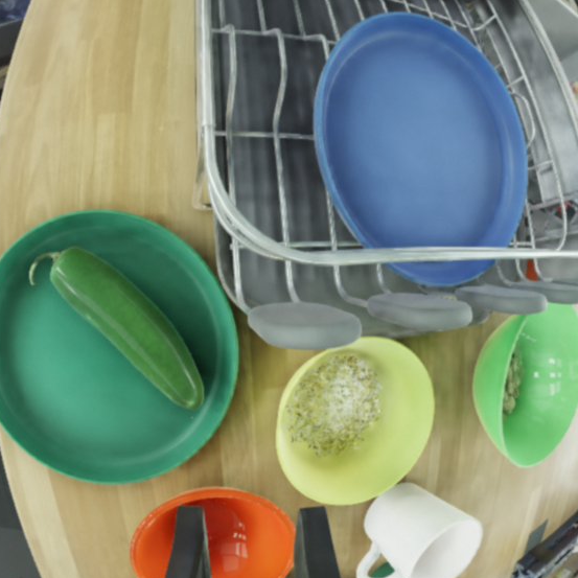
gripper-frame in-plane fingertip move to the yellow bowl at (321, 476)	2.2 inches to the right; 4.0 inches down
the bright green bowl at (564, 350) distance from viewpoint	10.1 inches
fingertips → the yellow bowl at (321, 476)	6.8 inches
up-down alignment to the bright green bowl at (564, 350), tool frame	1.6 inches down
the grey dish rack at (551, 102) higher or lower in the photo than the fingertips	Higher
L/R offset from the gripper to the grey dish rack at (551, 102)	11.2 inches to the right
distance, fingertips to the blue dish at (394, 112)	9.1 inches
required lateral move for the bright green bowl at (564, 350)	Right
